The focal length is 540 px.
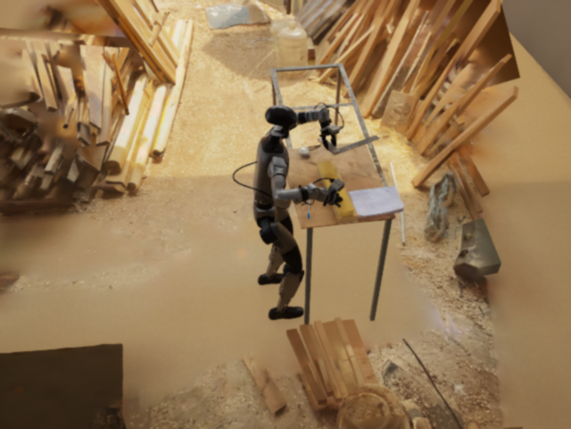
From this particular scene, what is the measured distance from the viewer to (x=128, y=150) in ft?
13.268

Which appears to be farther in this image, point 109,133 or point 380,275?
point 109,133

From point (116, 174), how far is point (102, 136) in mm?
310

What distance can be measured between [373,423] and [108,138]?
2486mm

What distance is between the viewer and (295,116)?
2411mm

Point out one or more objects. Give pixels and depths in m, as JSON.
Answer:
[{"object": "open white notebook", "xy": [368, 198], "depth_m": 2.615}, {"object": "dark steel try square", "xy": [333, 148], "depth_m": 2.771}]

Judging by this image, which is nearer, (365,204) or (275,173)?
(275,173)

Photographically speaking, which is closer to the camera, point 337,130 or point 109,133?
point 337,130

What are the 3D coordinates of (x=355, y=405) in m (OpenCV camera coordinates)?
(0.315, 0.857, 2.441)

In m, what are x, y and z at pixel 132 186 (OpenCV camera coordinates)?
(-1.091, -0.200, 3.866)

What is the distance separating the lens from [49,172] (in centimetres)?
348.6

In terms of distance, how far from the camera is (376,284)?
2894mm

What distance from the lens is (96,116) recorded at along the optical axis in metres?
3.665

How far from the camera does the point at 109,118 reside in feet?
12.297

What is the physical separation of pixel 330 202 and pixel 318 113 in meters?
0.532

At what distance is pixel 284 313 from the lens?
3.080 metres

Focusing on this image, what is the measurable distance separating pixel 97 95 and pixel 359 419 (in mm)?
2742

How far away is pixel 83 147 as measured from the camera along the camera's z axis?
3.734 meters
